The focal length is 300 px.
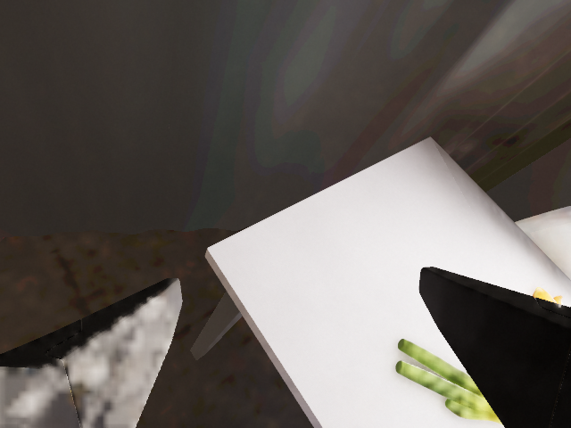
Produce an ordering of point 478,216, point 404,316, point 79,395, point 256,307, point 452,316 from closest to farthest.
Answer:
point 79,395
point 452,316
point 256,307
point 404,316
point 478,216

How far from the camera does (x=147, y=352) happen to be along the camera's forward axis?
0.081 metres

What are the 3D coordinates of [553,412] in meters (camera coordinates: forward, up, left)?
(0.063, -0.042, -0.056)

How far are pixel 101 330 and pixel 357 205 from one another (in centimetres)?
47.5

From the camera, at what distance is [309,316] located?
377mm

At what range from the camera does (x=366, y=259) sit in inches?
17.94

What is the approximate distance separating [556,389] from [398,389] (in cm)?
36.5

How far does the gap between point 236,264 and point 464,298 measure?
318mm

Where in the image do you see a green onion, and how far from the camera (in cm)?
(470,408), 37.0 cm

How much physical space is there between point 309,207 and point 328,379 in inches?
9.35

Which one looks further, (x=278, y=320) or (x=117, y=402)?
(x=278, y=320)

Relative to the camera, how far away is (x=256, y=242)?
0.405 metres

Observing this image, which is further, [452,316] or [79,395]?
[452,316]

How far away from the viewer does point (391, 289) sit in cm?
44.3

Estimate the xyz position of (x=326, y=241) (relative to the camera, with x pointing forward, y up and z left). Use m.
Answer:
(0.448, -0.041, -0.062)

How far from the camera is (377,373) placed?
37.0 cm

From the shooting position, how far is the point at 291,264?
1.334 feet

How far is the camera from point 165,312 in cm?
9.1
